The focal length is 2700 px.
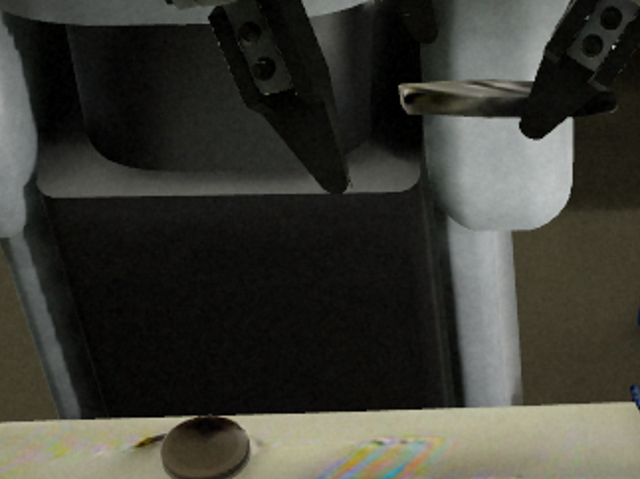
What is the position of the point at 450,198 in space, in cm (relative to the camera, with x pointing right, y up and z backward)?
(5.2, 1.6, -107.6)

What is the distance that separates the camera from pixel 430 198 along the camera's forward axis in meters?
1.130

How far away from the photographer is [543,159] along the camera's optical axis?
105.4 cm

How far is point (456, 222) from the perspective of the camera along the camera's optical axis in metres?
1.101

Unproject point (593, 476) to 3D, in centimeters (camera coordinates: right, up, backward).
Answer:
(7.7, -6.7, -75.9)

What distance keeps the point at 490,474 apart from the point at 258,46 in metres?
0.154

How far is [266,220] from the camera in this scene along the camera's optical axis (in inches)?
42.94

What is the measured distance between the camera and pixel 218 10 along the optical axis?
0.686m

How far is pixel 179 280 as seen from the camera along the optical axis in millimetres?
1127

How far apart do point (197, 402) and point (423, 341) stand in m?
0.113

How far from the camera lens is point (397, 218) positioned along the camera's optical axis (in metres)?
1.085

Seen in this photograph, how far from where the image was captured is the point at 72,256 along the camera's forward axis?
1.118 meters

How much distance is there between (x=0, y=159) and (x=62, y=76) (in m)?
0.063

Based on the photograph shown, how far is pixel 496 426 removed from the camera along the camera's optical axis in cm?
78.1

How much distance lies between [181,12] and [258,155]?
0.101 meters

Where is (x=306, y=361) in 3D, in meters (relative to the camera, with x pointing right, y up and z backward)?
(-0.006, -0.053, -1.169)
